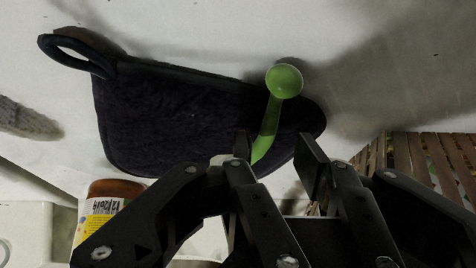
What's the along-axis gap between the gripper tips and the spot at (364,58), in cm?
0.8cm
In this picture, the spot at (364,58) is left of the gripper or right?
right
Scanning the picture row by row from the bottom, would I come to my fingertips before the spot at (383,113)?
yes
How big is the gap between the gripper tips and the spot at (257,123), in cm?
2.4cm
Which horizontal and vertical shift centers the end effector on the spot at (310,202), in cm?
right by 8.6cm / down by 16.9cm
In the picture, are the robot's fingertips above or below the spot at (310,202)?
above
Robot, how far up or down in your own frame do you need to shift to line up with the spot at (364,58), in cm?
up by 4.8cm
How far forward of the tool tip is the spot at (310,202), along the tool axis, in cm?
16.8cm
